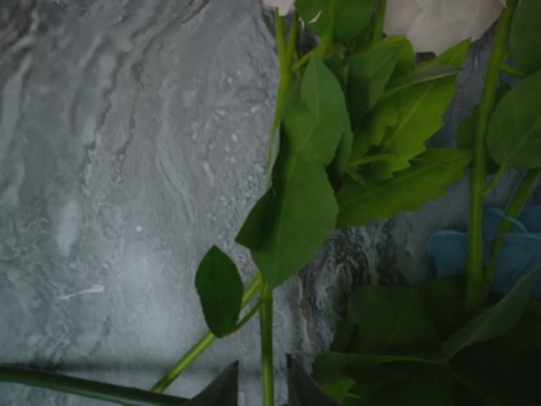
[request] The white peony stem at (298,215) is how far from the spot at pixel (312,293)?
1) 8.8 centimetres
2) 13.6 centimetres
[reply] 1
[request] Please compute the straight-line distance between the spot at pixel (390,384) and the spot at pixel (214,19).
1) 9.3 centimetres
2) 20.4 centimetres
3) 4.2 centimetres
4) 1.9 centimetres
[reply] 2
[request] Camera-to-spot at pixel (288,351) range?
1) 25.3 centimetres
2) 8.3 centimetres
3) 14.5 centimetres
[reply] 3
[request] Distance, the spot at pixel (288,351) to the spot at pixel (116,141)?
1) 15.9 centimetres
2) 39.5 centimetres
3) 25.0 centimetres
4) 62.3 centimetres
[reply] 1
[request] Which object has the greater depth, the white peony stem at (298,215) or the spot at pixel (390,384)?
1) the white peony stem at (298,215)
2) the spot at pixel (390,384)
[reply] 2
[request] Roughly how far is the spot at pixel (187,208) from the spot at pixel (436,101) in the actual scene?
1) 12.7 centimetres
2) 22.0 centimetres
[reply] 1
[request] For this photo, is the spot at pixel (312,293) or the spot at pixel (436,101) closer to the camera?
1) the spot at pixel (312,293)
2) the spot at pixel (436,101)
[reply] 2
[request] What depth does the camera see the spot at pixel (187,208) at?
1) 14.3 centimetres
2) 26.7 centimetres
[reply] 1
